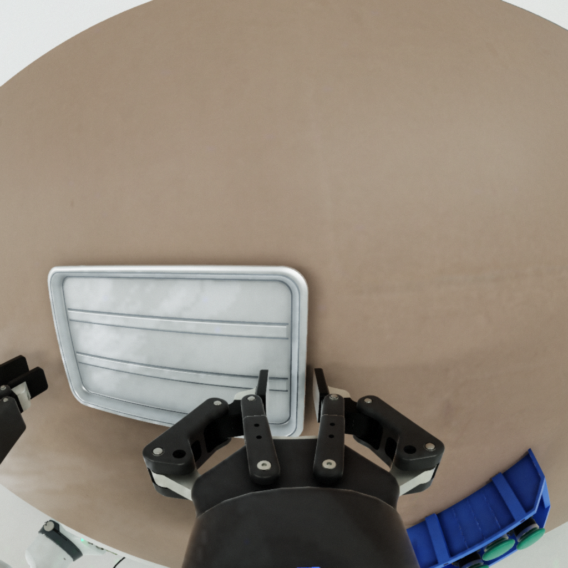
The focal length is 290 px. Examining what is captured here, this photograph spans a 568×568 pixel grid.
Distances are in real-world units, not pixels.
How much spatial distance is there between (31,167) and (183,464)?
0.305m

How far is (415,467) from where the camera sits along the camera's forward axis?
10.1 cm

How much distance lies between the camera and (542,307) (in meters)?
0.185

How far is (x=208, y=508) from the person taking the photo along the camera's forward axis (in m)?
0.081

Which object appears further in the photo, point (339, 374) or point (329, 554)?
point (339, 374)

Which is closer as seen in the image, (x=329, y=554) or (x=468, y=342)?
(x=329, y=554)

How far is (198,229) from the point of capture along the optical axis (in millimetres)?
200

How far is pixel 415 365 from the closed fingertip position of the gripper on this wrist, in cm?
9.7

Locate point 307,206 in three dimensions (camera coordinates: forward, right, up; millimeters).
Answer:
(191, 15, 52)

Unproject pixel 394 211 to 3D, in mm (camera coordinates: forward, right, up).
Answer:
(185, 75, 49)

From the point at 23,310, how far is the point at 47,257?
0.087m

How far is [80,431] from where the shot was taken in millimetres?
262

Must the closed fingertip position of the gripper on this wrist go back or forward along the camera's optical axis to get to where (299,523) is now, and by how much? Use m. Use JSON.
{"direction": "back", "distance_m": 0.147}

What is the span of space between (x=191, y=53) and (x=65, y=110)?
0.137 metres

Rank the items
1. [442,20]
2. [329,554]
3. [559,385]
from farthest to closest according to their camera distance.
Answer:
[559,385], [442,20], [329,554]

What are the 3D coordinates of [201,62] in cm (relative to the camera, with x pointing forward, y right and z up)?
(17.4, -6.4, 16.9)

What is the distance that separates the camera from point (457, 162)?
173mm

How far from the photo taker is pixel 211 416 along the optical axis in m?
0.137

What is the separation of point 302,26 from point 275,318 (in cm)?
22.4

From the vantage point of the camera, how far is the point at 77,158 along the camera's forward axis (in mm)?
197

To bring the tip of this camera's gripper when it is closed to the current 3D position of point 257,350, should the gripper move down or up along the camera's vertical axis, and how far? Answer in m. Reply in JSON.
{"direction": "up", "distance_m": 0.020}

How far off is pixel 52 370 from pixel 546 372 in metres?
0.518

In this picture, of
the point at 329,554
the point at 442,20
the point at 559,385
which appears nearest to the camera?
the point at 329,554

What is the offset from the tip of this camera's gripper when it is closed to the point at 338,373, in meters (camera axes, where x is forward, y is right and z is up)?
(0.011, 0.036, 0.002)

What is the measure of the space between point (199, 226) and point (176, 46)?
156mm

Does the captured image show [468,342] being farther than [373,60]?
Yes

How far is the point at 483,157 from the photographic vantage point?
0.169 meters
